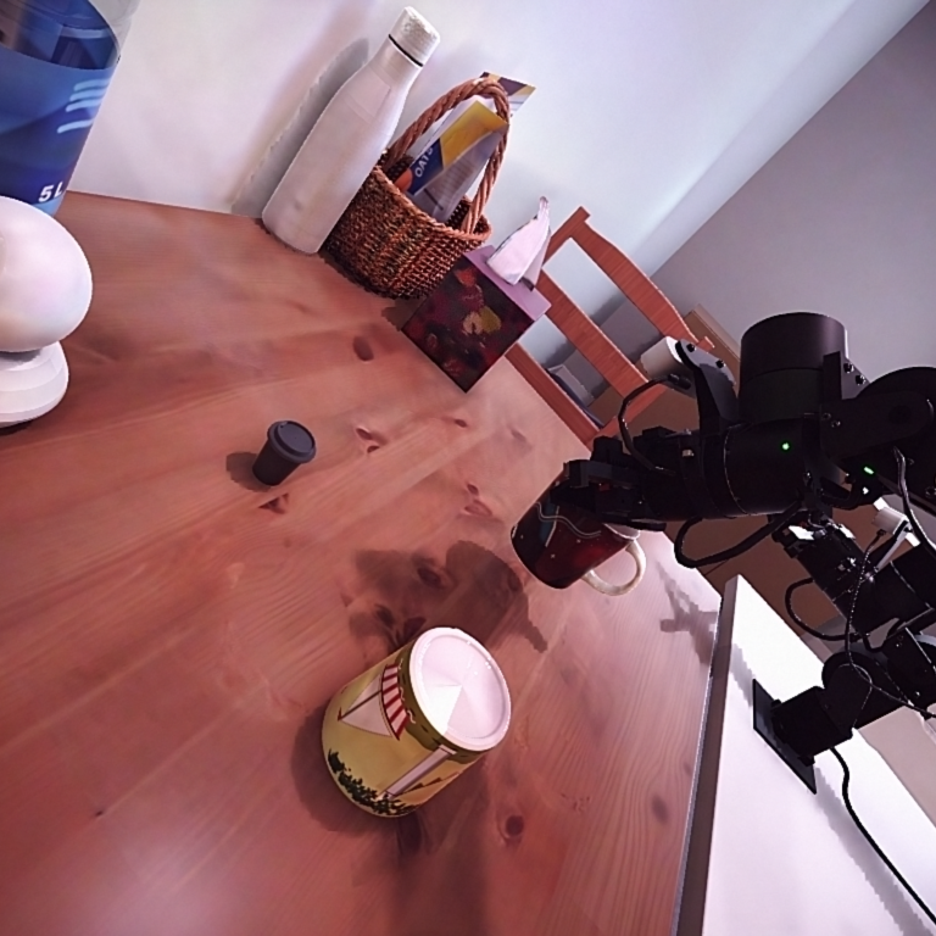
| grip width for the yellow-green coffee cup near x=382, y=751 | 73 millimetres |
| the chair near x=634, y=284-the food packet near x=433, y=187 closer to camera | The food packet |
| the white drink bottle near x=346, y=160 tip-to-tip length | 230 millimetres |
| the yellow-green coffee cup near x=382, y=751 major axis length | 107 millimetres |
